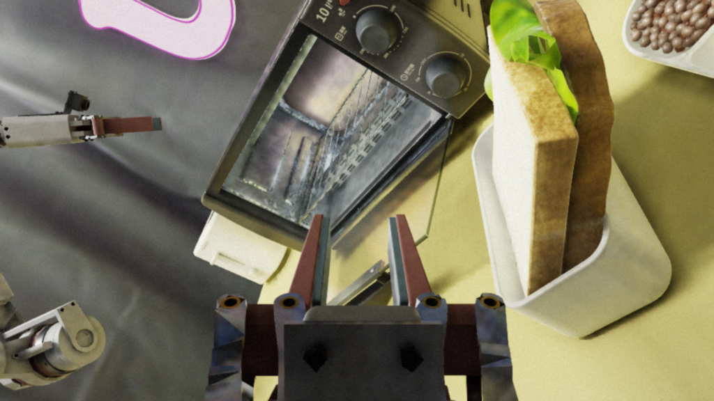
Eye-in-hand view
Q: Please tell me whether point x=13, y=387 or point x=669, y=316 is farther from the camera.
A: point x=13, y=387
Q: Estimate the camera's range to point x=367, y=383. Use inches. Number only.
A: 3.1
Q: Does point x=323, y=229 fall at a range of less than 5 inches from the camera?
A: no
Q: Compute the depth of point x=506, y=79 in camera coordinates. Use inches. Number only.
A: 8.5
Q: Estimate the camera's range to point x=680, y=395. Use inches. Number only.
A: 7.8
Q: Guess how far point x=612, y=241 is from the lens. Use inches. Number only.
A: 8.2
